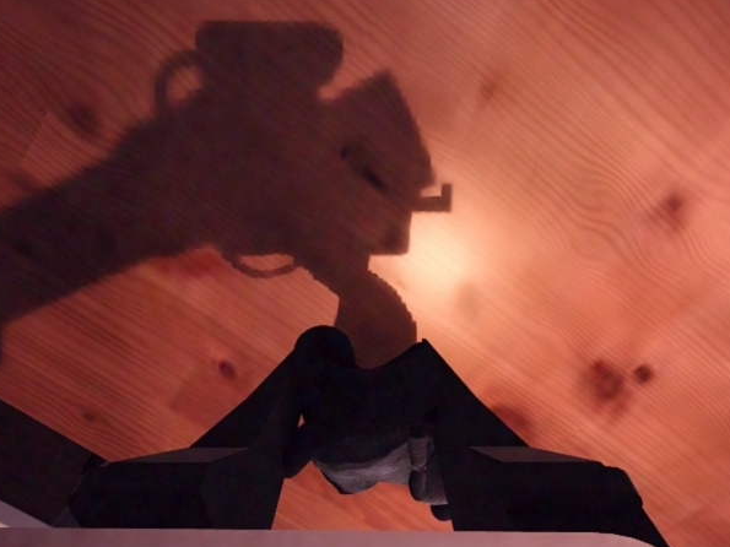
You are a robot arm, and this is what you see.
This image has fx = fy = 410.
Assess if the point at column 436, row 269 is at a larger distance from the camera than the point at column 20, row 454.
No

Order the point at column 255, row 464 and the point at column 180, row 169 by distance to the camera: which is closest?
The point at column 255, row 464

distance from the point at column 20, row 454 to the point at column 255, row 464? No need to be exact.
158 centimeters

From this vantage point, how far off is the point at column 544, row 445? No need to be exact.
33 centimeters

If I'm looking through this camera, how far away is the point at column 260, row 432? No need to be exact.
11 centimeters

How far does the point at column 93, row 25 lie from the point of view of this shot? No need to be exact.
25 centimeters

